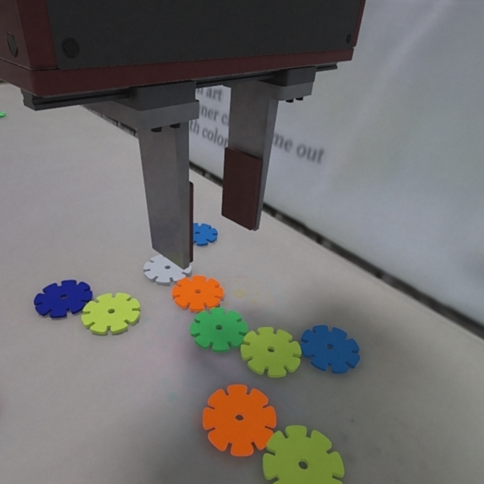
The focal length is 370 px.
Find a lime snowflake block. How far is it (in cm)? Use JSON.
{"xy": [94, 310], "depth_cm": 22.0}
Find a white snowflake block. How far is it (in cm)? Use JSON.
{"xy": [173, 272], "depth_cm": 25.6}
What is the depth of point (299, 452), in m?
0.16
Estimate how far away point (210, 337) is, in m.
0.21
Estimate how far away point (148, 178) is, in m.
0.16
